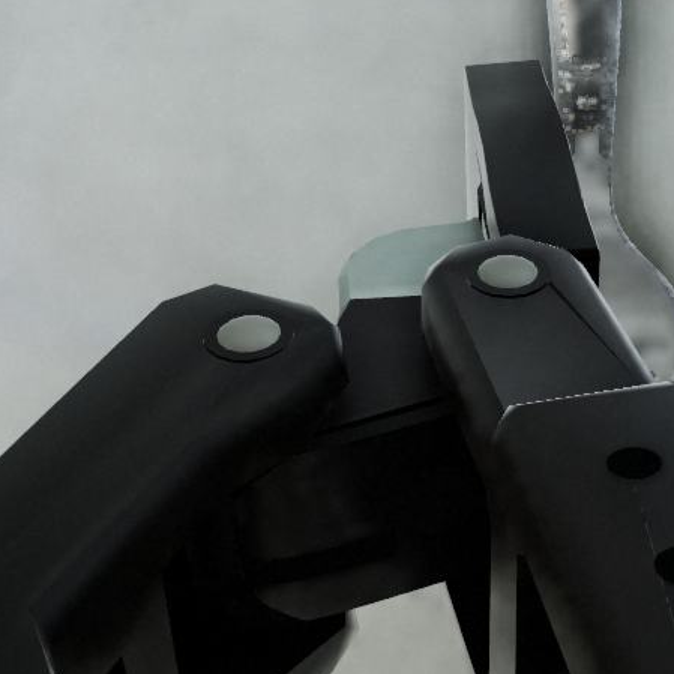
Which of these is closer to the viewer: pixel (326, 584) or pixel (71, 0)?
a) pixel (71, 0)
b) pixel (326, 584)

b) pixel (326, 584)

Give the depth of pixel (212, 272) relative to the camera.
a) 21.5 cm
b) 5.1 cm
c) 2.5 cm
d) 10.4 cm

a) 21.5 cm

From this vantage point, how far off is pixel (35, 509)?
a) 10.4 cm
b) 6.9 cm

a) 10.4 cm

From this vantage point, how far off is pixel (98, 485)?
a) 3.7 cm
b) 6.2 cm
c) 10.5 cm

c) 10.5 cm

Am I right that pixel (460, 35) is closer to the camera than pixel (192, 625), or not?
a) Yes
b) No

b) No

